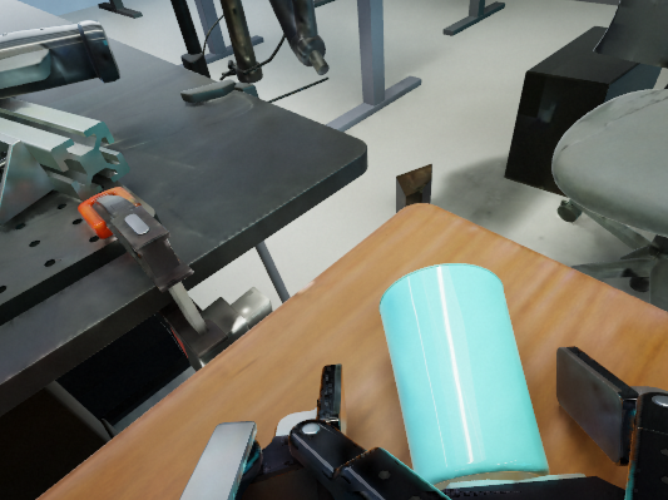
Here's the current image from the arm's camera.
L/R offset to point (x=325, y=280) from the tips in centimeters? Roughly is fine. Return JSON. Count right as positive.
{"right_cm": -5}
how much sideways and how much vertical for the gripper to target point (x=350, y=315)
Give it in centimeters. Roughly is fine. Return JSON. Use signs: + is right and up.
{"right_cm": -4, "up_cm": 1}
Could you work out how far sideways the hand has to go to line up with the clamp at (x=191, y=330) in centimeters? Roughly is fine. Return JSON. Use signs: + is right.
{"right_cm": -13}
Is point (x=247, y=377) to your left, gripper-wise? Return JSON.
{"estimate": true}
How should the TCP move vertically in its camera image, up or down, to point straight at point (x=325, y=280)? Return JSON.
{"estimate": "up"}
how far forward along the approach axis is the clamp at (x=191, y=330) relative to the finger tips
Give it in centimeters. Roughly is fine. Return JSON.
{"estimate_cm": 9}
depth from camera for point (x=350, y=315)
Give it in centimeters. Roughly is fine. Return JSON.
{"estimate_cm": 20}
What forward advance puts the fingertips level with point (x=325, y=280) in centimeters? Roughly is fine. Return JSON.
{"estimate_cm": 6}
